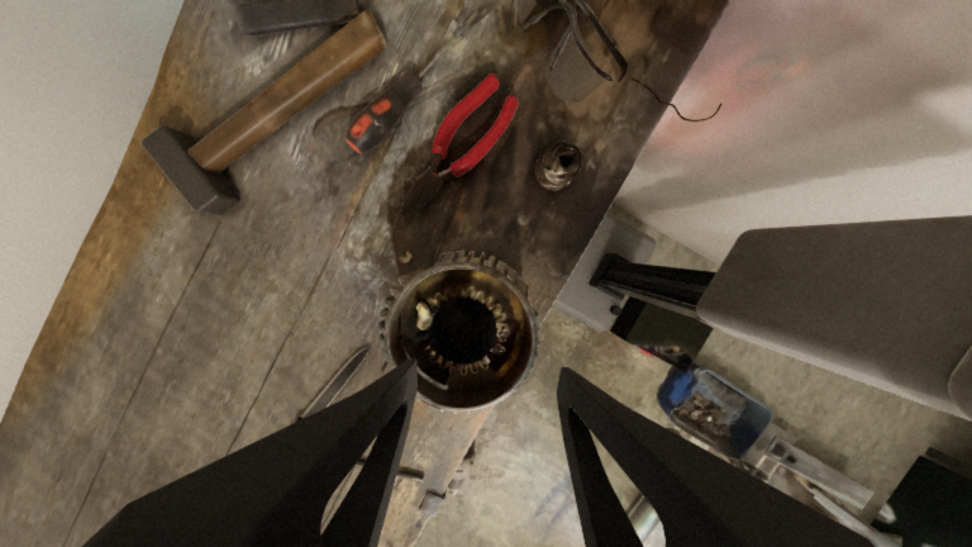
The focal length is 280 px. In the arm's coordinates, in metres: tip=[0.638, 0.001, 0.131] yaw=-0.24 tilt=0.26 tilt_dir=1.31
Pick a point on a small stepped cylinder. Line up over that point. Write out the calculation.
Small stepped cylinder: at (553, 175)
Where the gripper would land: (484, 300)
Gap right in the image ≈ 0.069 m
Gap up in the image ≈ 0.133 m
Image right, in the arm's axes = (cos(yaw), sin(yaw)) = (cos(-0.24), sin(-0.24)) = (0.971, -0.238)
Image up, in the arm's axes = (-sin(yaw), cos(yaw)) = (0.238, 0.971)
Move = gap right × image right + gap up × image up = 0.069 × (0.971, -0.238) + 0.133 × (0.238, 0.971) = (0.099, 0.113) m
Target = tip + move = (0.638, 0.001) + (0.099, 0.113) = (0.737, 0.114) m
Distance to move = √(0.099² + 0.113²) = 0.150 m
Already lined up (within 0.02 m)? 0.150 ≥ 0.02, so no
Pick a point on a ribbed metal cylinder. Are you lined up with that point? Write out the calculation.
Ribbed metal cylinder: at (487, 376)
Where the gripper would land: (484, 300)
Gap right in the image ≈ 0.008 m
Gap up in the image ≈ -0.073 m
Image right, in the arm's axes = (cos(yaw), sin(yaw)) = (cos(-0.24), sin(-0.24)) = (0.971, -0.238)
Image up, in the arm's axes = (-sin(yaw), cos(yaw)) = (0.238, 0.971)
Move = gap right × image right + gap up × image up = 0.008 × (0.971, -0.238) + (-0.073) × (0.238, 0.971) = (-0.010, -0.073) m
Target = tip + move = (0.638, 0.001) + (-0.010, -0.073) = (0.628, -0.072) m
Distance to move = √((-0.010)² + (-0.073)²) = 0.074 m
Lined up (within 0.02 m)? 0.074 ≥ 0.02, so no
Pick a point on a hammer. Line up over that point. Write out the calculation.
Hammer: at (275, 105)
Where the gripper would land: (484, 300)
Gap right in the image ≈ -0.243 m
Gap up in the image ≈ 0.192 m
Image right, in the arm's axes = (cos(yaw), sin(yaw)) = (cos(-0.24), sin(-0.24)) = (0.971, -0.238)
Image up, in the arm's axes = (-sin(yaw), cos(yaw)) = (0.238, 0.971)
Move = gap right × image right + gap up × image up = -0.243 × (0.971, -0.238) + 0.192 × (0.238, 0.971) = (-0.190, 0.244) m
Target = tip + move = (0.638, 0.001) + (-0.190, 0.244) = (0.448, 0.245) m
Distance to move = √((-0.190)² + 0.244²) = 0.309 m
Already lined up (within 0.02 m)? 0.309 ≥ 0.02, so no
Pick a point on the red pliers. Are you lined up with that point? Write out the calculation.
Red pliers: at (452, 119)
Where the gripper would land: (484, 300)
Gap right in the image ≈ -0.046 m
Gap up in the image ≈ 0.189 m
Image right, in the arm's axes = (cos(yaw), sin(yaw)) = (cos(-0.24), sin(-0.24)) = (0.971, -0.238)
Image up, in the arm's axes = (-sin(yaw), cos(yaw)) = (0.238, 0.971)
Move = gap right × image right + gap up × image up = -0.046 × (0.971, -0.238) + 0.189 × (0.238, 0.971) = (0.000, 0.194) m
Target = tip + move = (0.638, 0.001) + (0.000, 0.194) = (0.638, 0.195) m
Distance to move = √(0.000² + 0.194²) = 0.194 m
Lined up (within 0.02 m)? 0.194 ≥ 0.02, so no
